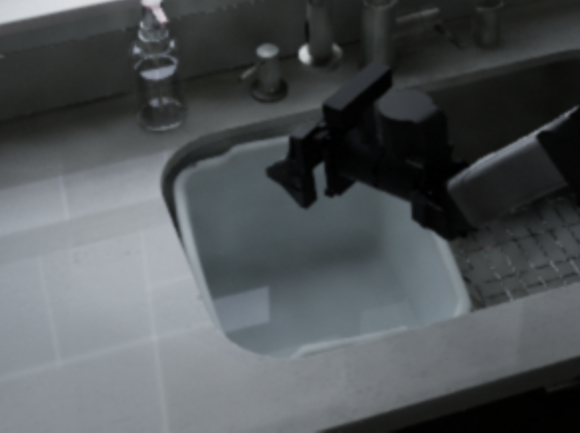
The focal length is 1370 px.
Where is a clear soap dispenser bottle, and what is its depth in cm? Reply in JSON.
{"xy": [163, 82], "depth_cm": 177.1}
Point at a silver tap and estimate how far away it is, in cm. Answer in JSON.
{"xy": [375, 12], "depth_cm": 183.7}
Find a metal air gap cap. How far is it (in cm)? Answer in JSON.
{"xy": [491, 38], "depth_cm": 193.3}
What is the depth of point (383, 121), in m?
1.428
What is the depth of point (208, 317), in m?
1.565
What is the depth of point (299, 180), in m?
1.515
